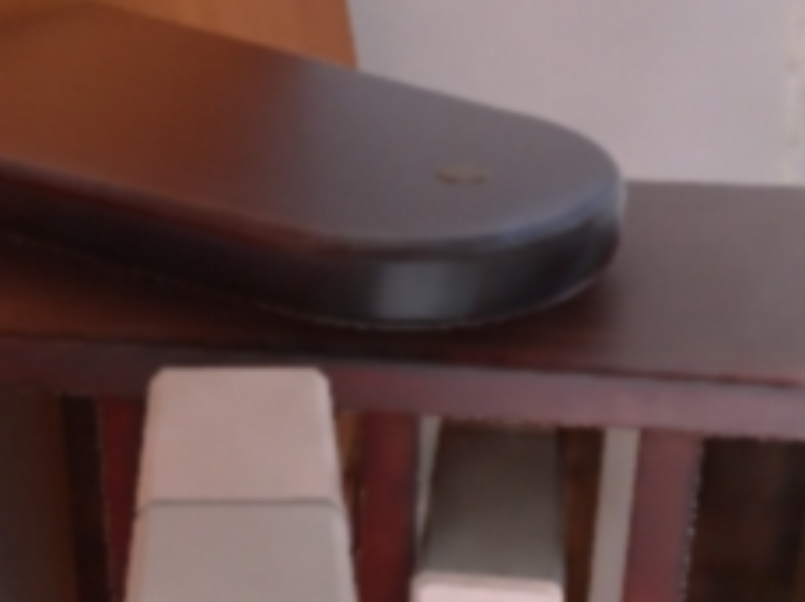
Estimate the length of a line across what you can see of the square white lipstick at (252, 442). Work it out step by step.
Physical size: about 2.1 cm
Opposite edges: (144, 442), (335, 442)
Apparent size = 335 - 144 = 191 px
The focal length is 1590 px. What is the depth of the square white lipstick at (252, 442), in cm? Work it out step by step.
Depth = focal length * physical size / apparent size = 1590 * 2.1 / 191 = 17.5 cm
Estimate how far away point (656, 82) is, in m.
0.384
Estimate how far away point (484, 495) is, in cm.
24.4
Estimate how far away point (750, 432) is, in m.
0.210
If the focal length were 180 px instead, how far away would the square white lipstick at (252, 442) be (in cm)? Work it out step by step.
Depth = focal length * physical size / apparent size = 180 * 2.1 / 191 = 2.0 cm
